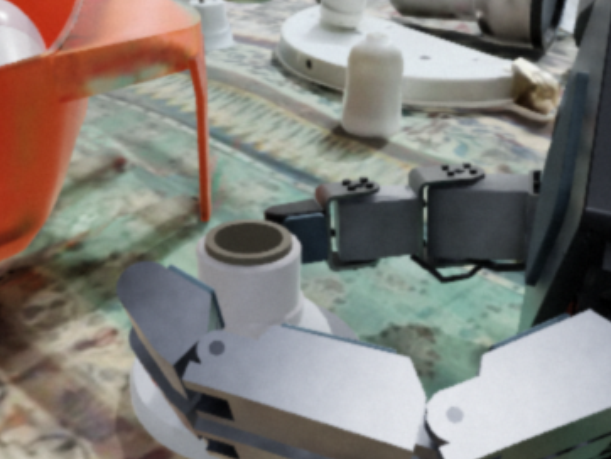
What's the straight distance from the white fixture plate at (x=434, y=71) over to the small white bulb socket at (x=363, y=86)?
About 9.2 cm

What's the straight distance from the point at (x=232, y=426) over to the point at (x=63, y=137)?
About 19.4 cm

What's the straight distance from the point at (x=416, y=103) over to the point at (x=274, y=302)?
About 35.0 cm

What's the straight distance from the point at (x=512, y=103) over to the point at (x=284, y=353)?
About 46.8 cm

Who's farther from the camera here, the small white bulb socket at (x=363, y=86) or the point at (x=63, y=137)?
The small white bulb socket at (x=363, y=86)

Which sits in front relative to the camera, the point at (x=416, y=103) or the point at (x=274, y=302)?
The point at (x=274, y=302)

